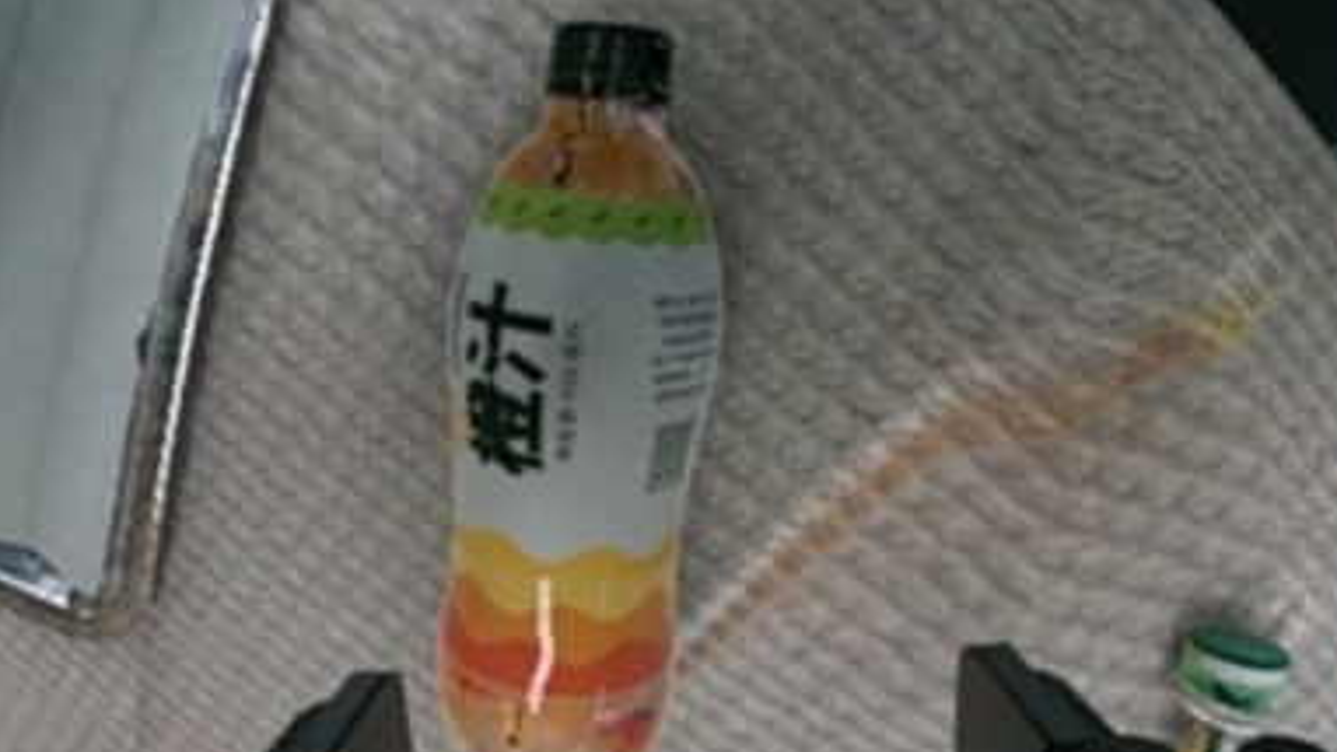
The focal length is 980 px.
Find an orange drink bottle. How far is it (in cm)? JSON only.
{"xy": [530, 638], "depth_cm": 24.2}
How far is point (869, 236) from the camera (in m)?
0.272
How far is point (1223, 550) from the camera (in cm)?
30.1
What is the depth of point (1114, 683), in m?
0.319
